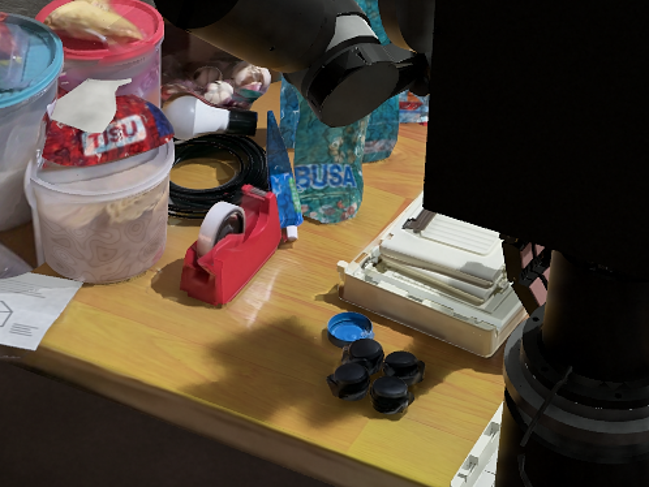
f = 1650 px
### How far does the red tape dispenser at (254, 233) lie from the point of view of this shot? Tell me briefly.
Close to 2.18 m.

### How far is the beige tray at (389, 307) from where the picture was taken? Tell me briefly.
2.10 m.

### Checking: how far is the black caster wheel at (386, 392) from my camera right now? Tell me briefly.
Estimated at 1.96 m.

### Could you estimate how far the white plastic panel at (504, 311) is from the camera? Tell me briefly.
Around 2.05 m.

